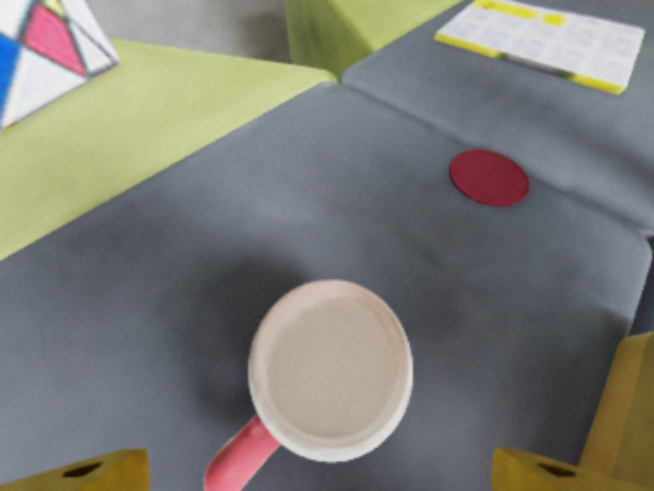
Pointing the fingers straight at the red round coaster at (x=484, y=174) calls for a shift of 18.9 cm to the right and 11.7 cm up.
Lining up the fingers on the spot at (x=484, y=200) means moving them 17.7 cm to the right and 8.5 cm up.
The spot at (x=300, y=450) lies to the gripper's left.
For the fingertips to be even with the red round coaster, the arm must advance 25.4 cm.
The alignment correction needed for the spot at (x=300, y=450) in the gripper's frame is 1.0 cm to the left and 4.0 cm down.
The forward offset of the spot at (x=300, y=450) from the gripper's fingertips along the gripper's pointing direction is 4.6 cm.
